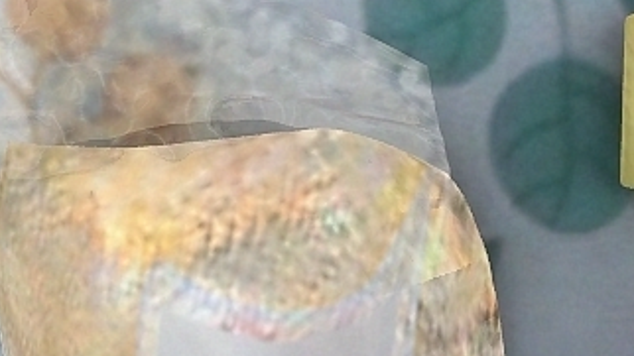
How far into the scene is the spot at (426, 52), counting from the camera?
approx. 21.1cm
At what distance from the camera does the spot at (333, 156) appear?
approx. 17.8cm
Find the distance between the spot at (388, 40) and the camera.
approx. 21.1cm
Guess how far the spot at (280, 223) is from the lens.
approx. 16.9cm
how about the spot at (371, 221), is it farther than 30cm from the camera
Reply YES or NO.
NO
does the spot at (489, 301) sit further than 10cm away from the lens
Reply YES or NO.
YES
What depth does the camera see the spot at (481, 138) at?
approx. 21.3cm
